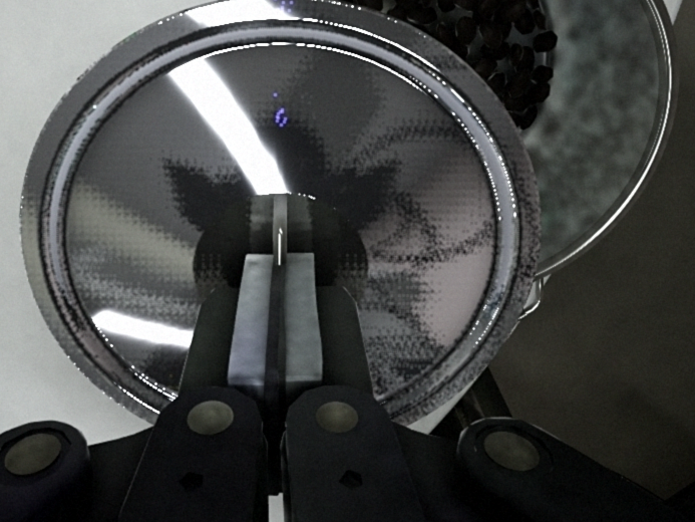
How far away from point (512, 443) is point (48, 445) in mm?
49

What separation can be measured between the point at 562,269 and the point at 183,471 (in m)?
1.132

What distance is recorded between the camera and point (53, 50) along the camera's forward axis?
0.192 m

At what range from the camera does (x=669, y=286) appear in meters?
1.157

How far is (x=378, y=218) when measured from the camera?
11.1 centimetres

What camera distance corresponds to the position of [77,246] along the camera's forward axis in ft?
0.366

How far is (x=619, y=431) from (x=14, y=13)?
4.559 feet

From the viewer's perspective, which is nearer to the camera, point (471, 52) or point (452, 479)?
point (452, 479)

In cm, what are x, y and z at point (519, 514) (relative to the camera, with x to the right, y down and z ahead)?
(1.6, 2.4, 6.0)

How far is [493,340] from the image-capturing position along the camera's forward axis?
0.128 m

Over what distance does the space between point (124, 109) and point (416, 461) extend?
0.074m

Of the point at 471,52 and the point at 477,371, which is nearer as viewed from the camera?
the point at 477,371

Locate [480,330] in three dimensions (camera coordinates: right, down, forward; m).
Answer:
(0.027, 0.014, 0.128)

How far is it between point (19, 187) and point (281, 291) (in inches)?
6.61

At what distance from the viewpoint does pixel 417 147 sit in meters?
0.107

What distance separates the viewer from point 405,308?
123 mm

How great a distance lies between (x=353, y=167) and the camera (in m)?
0.106

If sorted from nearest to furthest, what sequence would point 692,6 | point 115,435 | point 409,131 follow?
point 409,131 → point 115,435 → point 692,6

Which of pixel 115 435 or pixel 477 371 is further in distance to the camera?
pixel 115 435

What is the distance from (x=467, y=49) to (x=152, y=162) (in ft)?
0.432

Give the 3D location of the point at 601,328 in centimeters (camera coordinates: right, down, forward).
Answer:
(47.6, 12.7, 119.1)

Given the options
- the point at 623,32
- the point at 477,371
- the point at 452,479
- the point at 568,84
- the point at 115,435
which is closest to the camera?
the point at 452,479

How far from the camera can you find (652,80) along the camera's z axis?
0.151m
